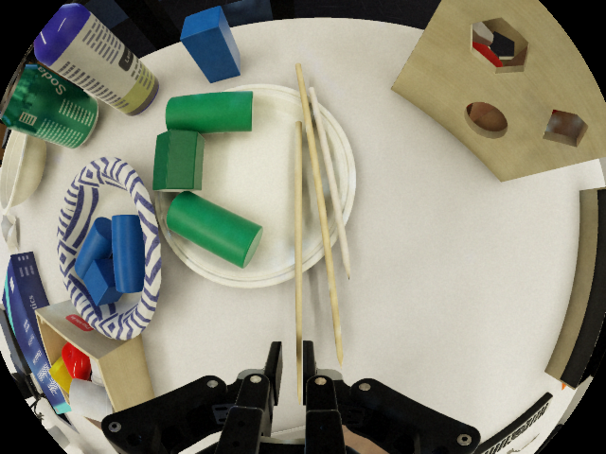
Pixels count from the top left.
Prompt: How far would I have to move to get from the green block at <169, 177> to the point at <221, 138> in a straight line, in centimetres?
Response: Just about 5.3 centimetres.

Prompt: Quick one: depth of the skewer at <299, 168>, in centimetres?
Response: That's 14.0 centimetres.

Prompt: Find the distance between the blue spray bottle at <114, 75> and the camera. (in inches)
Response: The camera is 3.9 inches from the blue spray bottle at <114, 75>.

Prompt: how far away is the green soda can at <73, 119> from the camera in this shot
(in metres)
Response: Depth: 0.121 metres.

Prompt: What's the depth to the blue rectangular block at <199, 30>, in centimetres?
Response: Roughly 9.5 centimetres.

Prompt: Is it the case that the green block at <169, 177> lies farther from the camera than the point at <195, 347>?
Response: No

